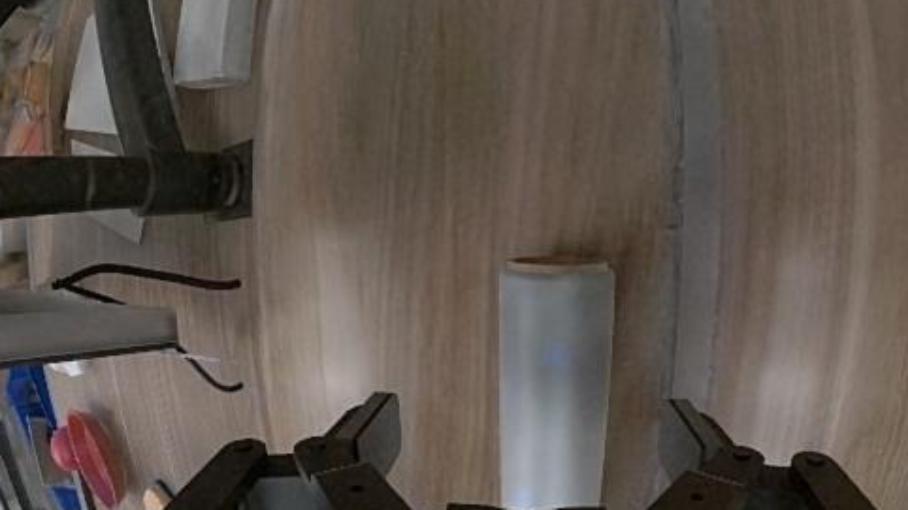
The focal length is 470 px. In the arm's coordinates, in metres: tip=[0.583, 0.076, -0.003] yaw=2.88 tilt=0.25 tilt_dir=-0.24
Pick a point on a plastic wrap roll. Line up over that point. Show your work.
Plastic wrap roll: pixel (558, 345)
Spot straight below the gripper: (546, 393)
Error right in the picture ≈ 0.004 m
Error up in the picture ≈ 0.020 m
Picture right, in the arm's axes = (cos(yaw), sin(yaw)) = (cos(2.88), sin(2.88)) = (-0.966, 0.259)
Picture up, in the arm's axes = (-sin(yaw), cos(yaw)) = (-0.259, -0.966)
Move = error right × picture right + error up × picture up = 0.004 × (-0.966, 0.259) + 0.020 × (-0.259, -0.966) = (-0.009, -0.018) m
Goal = tip + move = (0.583, 0.076) + (-0.009, -0.018) = (0.574, 0.058) m
Length of the move = √((-0.009)² + (-0.018)²) = 0.02012 m
Lined up to begin with (within 0.02 m)? 0.02012 ≥ 0.02, so no
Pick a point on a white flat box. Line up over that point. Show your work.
White flat box: pixel (223, 59)
Spot straight below the gripper: (546, 393)
Error right in the picture ≈ -0.255 m
Error up in the picture ≈ 0.191 m
Picture right, in the arm's axes = (cos(yaw), sin(yaw)) = (cos(2.88), sin(2.88)) = (-0.966, 0.259)
Picture up, in the arm's axes = (-sin(yaw), cos(yaw)) = (-0.259, -0.966)
Move = error right × picture right + error up × picture up = -0.255 × (-0.966, 0.259) + 0.191 × (-0.259, -0.966) = (0.197, -0.251) m
Goal = tip + move = (0.583, 0.076) + (0.197, -0.251) = (0.780, -0.175) m
Length of the move = √(0.197² + (-0.251)²) = 0.319 m
Lined up to begin with (within 0.02 m)? 0.319 ≥ 0.02, so no
